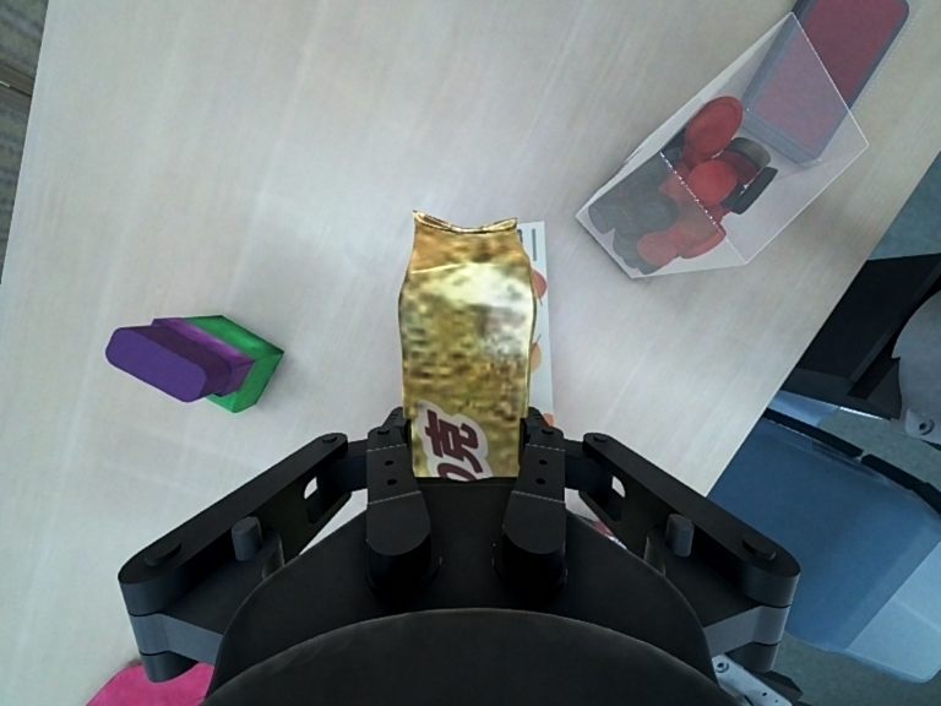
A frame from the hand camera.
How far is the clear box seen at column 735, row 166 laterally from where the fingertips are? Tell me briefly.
Looks like 13.7 cm to the right.
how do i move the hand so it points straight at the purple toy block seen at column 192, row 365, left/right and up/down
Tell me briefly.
I'd say 17.6 cm to the left and 2.0 cm up.
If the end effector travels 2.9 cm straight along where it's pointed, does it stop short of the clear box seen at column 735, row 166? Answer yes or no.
No
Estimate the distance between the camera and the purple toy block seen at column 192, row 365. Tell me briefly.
Looks like 18.0 cm.
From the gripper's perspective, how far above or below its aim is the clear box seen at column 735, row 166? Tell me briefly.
12.9 cm up.
